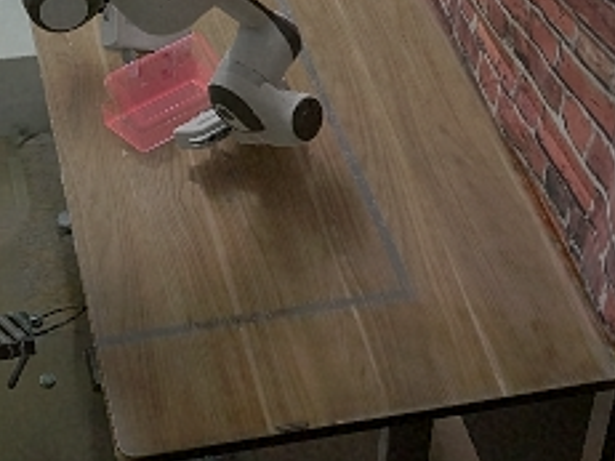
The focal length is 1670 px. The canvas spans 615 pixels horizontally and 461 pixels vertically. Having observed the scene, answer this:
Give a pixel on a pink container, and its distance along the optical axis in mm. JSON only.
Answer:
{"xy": [161, 94], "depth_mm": 2764}

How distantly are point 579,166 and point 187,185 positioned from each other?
2.054ft

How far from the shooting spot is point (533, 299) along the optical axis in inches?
100.49

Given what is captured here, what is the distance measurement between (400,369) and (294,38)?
0.54 meters

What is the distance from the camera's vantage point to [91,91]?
289.7cm

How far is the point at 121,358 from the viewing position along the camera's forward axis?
2435 mm

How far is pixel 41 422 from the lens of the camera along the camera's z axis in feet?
11.40

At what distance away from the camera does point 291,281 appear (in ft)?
8.42

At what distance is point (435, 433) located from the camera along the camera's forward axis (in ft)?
11.45

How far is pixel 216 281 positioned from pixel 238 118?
9.90 inches

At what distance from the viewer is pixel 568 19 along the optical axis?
2.52 metres

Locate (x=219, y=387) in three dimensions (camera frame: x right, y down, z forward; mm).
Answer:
(-126, 226, 2400)

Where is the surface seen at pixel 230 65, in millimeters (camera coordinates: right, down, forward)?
(-118, -253, 2557)

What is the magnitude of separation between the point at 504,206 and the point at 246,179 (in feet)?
1.38

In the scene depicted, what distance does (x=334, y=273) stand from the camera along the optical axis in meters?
2.58
